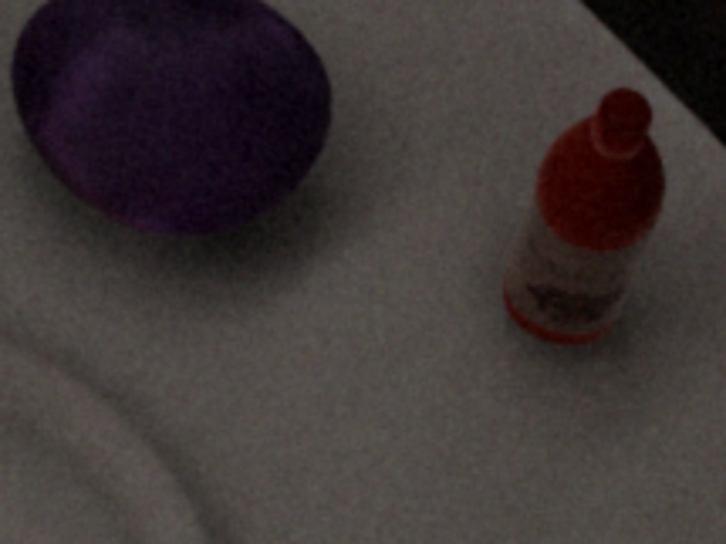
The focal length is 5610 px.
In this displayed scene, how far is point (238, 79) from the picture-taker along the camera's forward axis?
1.383 metres

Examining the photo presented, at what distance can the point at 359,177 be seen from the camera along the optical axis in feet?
4.746

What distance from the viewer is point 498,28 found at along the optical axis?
58.09 inches

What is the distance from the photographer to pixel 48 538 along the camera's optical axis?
1380 millimetres

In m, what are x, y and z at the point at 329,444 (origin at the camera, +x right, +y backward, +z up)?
(-0.008, -1.408, -0.043)

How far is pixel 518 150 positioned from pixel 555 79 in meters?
0.025

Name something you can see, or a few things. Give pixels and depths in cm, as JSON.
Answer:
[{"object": "purple fruit", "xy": [123, 106], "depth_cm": 138.2}, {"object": "red sauce bottle", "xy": [552, 278], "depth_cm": 140.0}]

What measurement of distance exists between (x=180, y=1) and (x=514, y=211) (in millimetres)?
118

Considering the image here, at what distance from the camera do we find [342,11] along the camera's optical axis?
146.9 centimetres

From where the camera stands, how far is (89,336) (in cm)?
141.1

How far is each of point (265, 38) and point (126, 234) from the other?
70 mm

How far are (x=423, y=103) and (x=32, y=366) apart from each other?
0.142 m

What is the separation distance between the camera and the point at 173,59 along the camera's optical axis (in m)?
1.379

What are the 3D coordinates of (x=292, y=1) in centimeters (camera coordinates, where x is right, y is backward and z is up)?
(-1.9, -146.8, 7.1)

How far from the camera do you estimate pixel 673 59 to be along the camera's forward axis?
2401 mm
